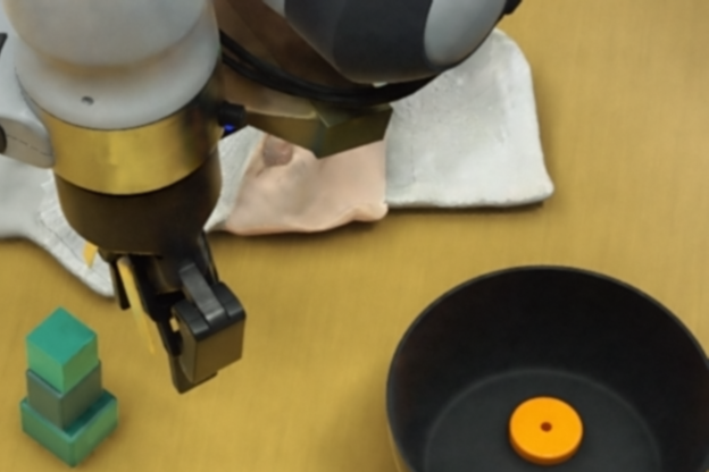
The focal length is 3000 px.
The straight-line distance between the grey-teal block at column 43, row 395 and the orange disc at column 526, row 416 is 0.8ft.
